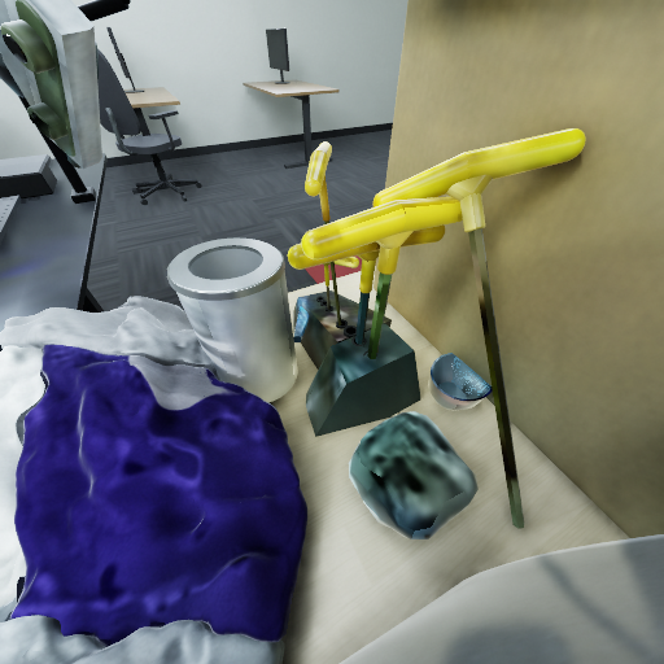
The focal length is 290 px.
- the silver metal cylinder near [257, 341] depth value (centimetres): 25.9
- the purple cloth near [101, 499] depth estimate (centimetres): 17.7
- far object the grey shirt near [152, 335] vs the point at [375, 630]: grey shirt near [152, 335]
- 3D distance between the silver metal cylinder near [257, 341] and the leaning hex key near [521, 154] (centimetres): 23.0
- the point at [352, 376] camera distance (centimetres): 26.9
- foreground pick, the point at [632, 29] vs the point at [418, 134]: point at [632, 29]
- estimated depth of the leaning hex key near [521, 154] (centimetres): 17.7
